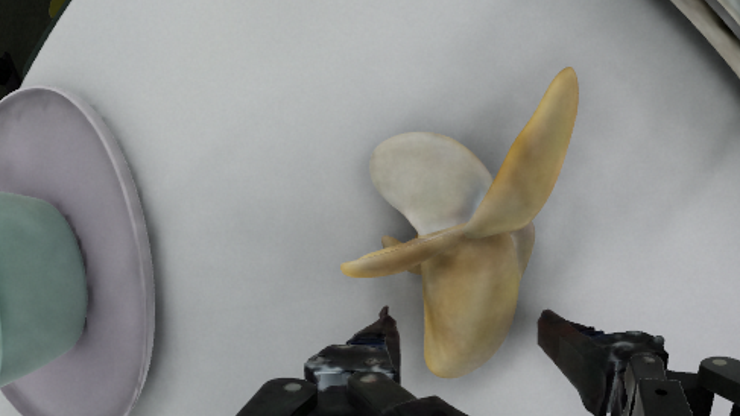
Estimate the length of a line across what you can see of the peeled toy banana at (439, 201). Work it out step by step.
Real span ≈ 7.4 cm
Opposite edges: (370, 179), (534, 231)
Apparent span = √((534 - 370)² + (231 - 179)²) = 172 px
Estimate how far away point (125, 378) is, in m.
0.24
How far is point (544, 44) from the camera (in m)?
0.19
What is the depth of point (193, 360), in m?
0.23
